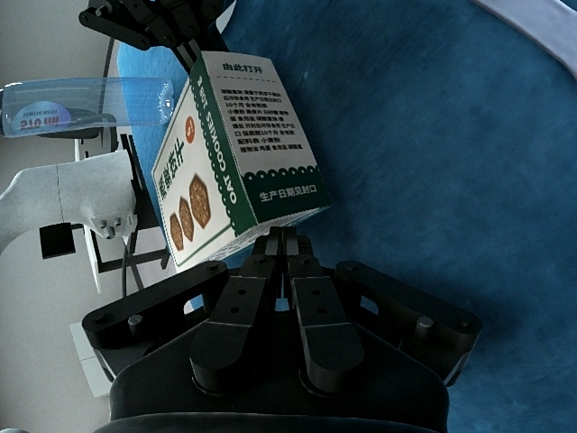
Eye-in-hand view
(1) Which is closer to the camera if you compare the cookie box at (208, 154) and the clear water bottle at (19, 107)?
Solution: The cookie box.
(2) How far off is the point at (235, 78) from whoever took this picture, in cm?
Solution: 14.0 cm.
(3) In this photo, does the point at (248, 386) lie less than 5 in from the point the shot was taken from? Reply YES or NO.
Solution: YES.
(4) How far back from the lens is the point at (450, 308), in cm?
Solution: 8.0 cm.
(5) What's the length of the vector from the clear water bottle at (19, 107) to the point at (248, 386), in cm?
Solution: 31.9 cm.
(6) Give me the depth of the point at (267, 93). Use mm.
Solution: 149 mm.
